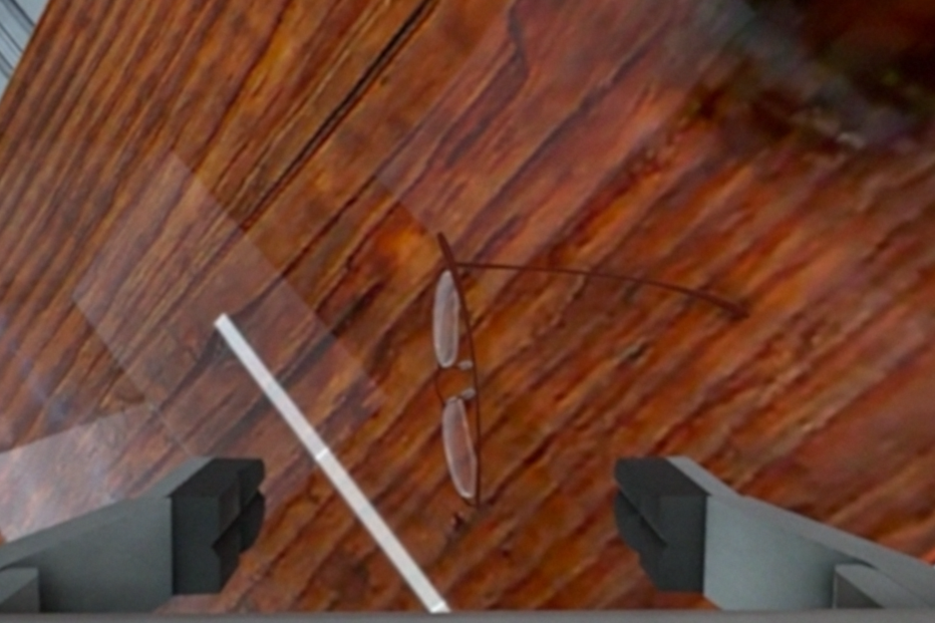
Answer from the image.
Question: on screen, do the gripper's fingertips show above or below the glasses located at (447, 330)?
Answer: below

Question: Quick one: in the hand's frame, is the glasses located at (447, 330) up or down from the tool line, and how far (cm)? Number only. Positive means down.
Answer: -1.8

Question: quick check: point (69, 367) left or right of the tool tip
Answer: left

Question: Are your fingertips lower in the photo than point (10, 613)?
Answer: nope

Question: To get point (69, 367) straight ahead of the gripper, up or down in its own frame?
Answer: down

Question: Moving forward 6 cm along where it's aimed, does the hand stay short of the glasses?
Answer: yep

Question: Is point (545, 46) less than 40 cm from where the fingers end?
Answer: yep

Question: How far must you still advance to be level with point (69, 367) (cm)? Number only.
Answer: 20.7

